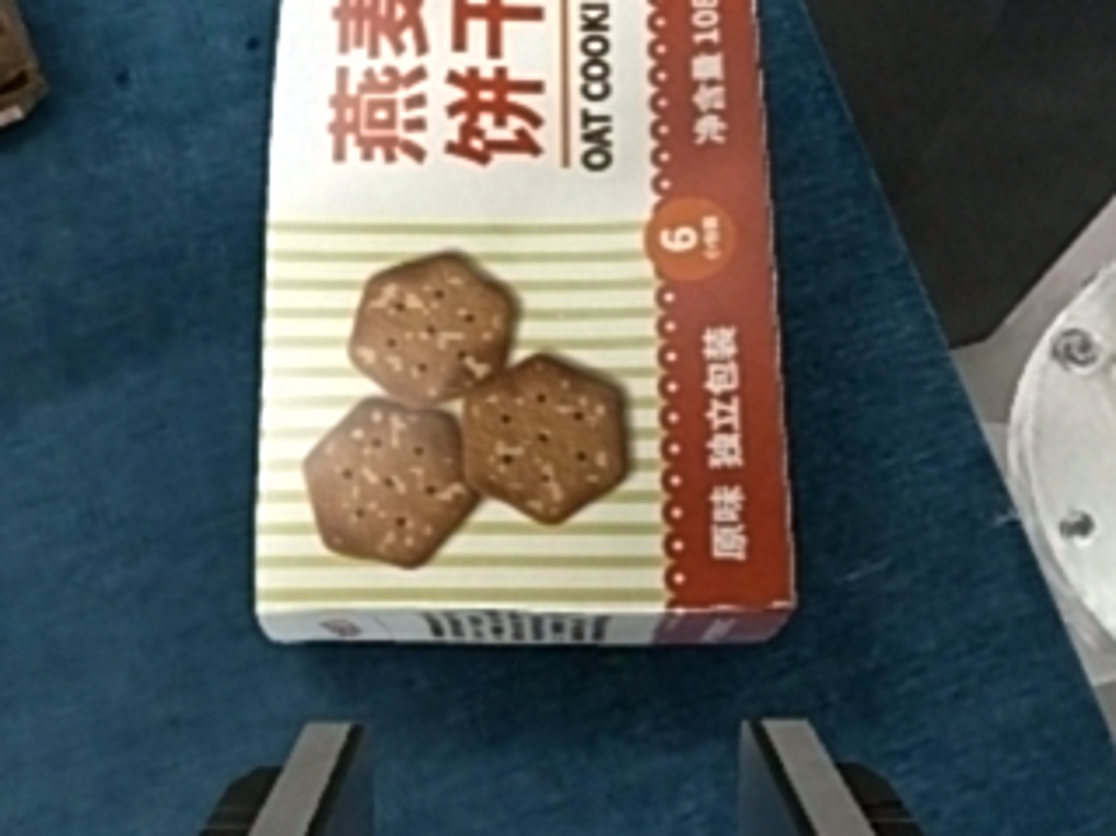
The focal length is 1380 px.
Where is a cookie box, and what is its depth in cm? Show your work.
Position in the image: (530, 169)
Opposite edges: (266, 279), (776, 279)
Span in pixels = 776 - 266 = 510 px
True span: about 10.0 cm
Distance from the camera = focal length * true span / span in pixels = 1380 * 10.0 / 510 = 27.1 cm
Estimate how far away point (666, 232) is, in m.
0.274
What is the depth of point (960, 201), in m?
0.670
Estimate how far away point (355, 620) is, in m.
0.267
